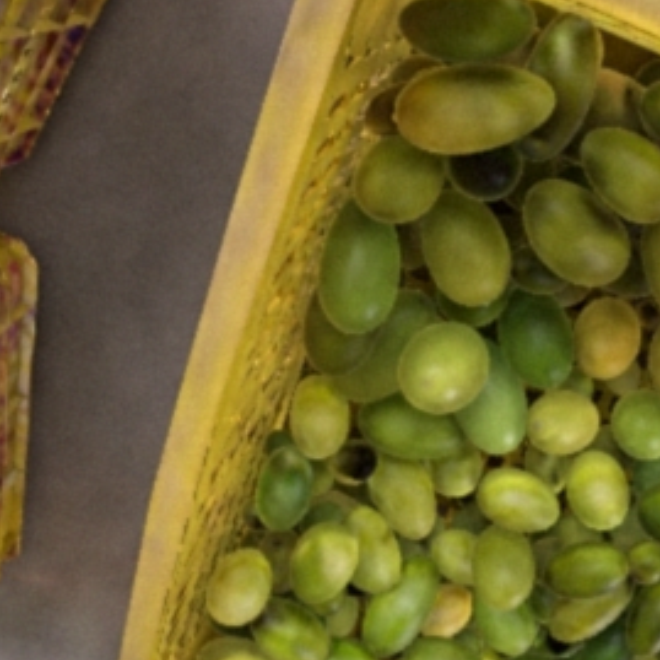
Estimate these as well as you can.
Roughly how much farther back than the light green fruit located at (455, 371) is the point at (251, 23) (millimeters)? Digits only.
84

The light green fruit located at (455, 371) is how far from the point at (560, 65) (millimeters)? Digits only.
151

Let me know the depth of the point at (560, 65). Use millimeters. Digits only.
320

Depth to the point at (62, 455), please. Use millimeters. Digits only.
636

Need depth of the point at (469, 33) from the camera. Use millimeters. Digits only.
279

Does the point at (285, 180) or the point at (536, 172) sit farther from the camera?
point at (536, 172)

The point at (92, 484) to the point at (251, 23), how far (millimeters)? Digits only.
405

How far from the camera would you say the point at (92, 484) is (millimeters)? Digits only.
644

